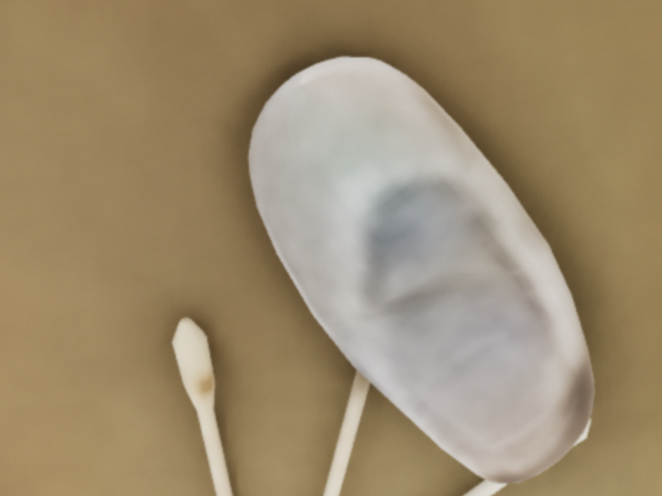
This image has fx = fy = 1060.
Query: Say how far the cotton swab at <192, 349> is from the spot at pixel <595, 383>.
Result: 6.0cm
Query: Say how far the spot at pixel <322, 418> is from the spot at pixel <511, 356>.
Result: 3.4cm
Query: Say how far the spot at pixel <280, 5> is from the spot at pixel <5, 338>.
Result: 6.1cm
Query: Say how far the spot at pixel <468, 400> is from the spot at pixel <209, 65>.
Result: 5.4cm
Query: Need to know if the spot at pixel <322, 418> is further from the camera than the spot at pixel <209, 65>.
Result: yes
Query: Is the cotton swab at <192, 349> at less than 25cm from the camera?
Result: yes
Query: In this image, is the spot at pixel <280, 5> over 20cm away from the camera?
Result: no
